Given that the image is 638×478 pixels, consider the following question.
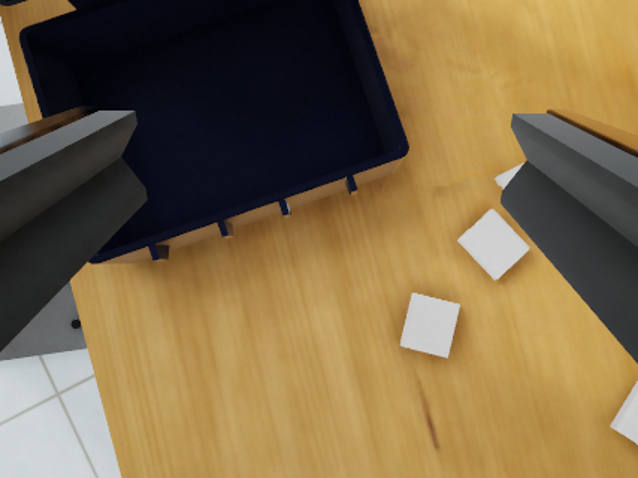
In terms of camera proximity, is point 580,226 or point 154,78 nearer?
point 580,226

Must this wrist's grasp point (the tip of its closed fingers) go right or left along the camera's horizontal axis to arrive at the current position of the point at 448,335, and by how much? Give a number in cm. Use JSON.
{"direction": "right", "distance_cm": 5.1}

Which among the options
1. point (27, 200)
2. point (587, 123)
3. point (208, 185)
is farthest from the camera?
point (208, 185)

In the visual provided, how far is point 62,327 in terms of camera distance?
36.83 inches

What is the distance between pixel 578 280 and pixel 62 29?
7.70 inches

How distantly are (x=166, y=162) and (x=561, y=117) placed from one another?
16.4 cm

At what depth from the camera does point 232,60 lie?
229 mm

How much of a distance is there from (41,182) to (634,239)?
0.276ft

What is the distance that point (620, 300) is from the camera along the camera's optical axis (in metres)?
0.072

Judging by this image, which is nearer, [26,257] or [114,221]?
[26,257]

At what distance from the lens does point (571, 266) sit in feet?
0.279

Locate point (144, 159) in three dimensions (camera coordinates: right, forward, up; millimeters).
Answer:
(-73, 227, 33)

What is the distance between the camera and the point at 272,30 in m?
0.229

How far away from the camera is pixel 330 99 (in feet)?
0.744

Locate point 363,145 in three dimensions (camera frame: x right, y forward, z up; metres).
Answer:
(0.019, 0.225, 0.039)

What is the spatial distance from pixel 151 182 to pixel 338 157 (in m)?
0.078

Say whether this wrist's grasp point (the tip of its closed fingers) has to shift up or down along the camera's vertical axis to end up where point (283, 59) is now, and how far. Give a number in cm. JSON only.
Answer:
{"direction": "up", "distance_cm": 5.3}

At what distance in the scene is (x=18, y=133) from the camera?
9.0 centimetres

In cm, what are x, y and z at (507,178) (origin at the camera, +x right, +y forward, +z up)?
(7.7, 22.0, 2.5)

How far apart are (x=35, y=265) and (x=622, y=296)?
8.3cm

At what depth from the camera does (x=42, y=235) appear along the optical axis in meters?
0.084

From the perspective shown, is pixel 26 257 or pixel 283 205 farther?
pixel 283 205

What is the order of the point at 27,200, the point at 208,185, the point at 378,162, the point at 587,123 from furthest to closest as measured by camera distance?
the point at 208,185
the point at 378,162
the point at 587,123
the point at 27,200

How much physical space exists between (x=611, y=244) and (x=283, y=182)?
6.24 inches

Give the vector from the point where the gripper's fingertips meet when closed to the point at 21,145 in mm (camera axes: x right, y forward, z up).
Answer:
(-48, -44, -8)

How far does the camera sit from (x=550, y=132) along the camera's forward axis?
9.6 cm

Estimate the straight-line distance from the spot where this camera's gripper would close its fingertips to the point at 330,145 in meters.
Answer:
0.097
